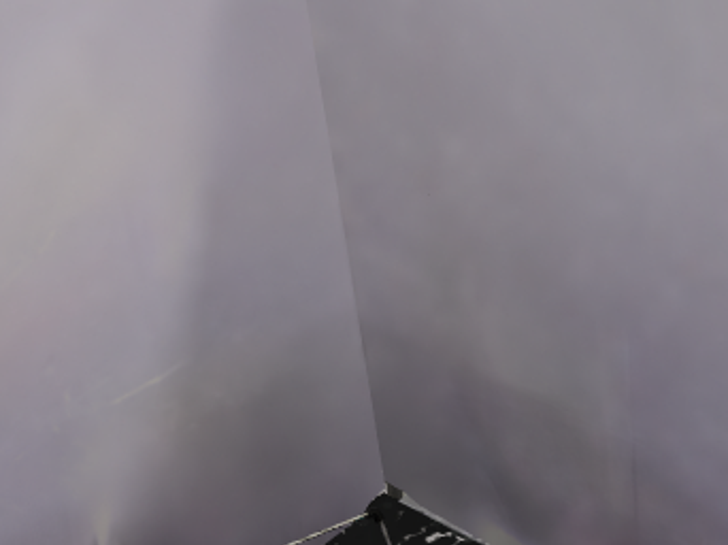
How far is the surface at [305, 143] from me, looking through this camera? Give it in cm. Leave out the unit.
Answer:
285
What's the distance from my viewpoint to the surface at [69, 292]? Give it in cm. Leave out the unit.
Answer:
271
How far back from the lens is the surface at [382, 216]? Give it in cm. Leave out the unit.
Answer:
287
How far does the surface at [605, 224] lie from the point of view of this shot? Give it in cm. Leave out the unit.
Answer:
260
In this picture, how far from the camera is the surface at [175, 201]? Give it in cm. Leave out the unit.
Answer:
276
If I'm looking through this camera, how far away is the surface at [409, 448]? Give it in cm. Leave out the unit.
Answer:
306
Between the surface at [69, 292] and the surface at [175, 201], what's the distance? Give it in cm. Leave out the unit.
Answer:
15
